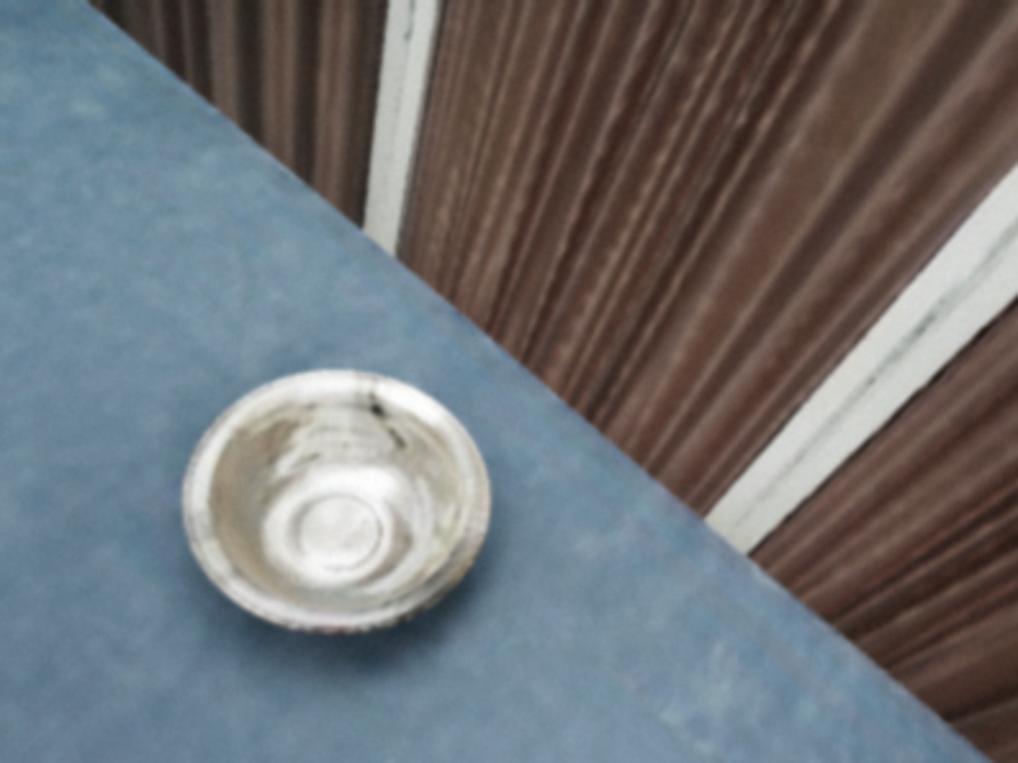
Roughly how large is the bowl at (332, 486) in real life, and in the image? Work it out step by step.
Physical span ~ 13.6 cm
Edge pixels: (182, 502), (490, 502)
Span in the image = 490 - 182 = 308 px
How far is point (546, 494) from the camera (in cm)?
46.7
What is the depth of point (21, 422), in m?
0.411
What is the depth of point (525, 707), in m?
0.398
